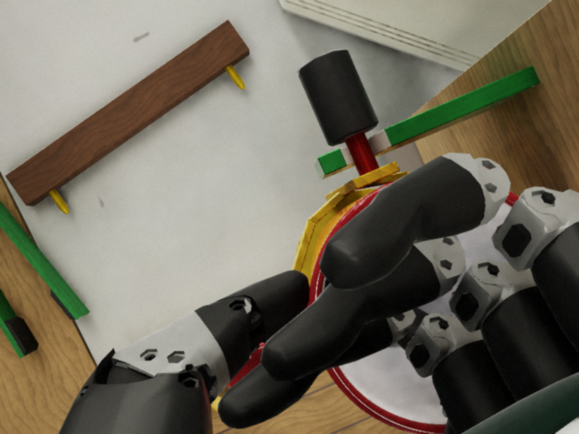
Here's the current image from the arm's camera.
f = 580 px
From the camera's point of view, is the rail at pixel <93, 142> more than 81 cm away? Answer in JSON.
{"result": false}
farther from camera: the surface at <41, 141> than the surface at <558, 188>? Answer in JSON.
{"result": true}
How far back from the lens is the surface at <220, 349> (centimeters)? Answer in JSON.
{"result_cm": 14}
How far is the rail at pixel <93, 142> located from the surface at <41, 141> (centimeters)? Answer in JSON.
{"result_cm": 4}
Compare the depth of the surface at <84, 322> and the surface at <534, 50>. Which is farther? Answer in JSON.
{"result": "surface at <84, 322>"}
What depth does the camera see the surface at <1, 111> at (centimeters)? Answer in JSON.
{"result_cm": 44}
